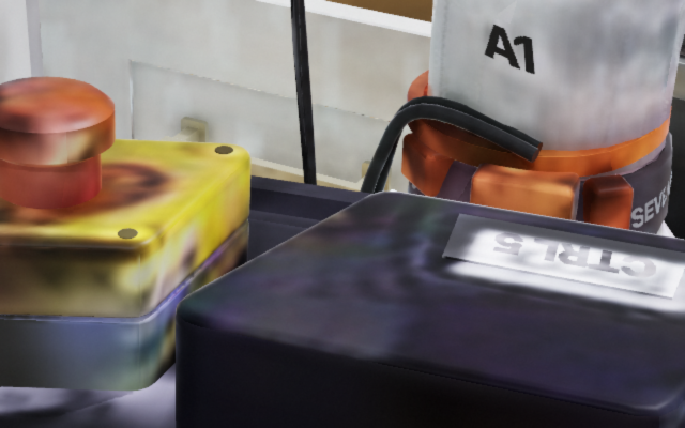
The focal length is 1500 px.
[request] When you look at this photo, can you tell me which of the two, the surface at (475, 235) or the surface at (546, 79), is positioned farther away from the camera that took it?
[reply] The surface at (546, 79) is more distant.
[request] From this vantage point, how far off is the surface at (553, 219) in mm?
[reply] 449 millimetres or so.
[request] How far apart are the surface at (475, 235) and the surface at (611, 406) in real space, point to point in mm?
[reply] Just about 86 millimetres.
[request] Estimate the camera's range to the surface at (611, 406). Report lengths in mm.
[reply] It's about 364 millimetres away.
